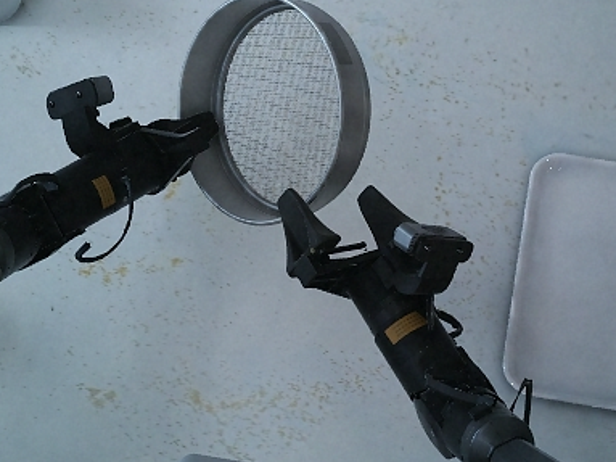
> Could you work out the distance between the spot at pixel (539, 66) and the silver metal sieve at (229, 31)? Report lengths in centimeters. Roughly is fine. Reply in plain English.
Roughly 38 centimetres.
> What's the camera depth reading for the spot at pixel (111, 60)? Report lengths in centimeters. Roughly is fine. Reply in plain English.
About 203 centimetres from the camera.
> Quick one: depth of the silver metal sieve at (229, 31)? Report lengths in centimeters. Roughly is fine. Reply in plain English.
Around 181 centimetres.
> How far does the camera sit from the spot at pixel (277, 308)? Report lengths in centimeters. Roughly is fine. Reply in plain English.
193 centimetres.
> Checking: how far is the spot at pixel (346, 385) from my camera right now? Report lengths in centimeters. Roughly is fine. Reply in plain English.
Depth: 190 centimetres.
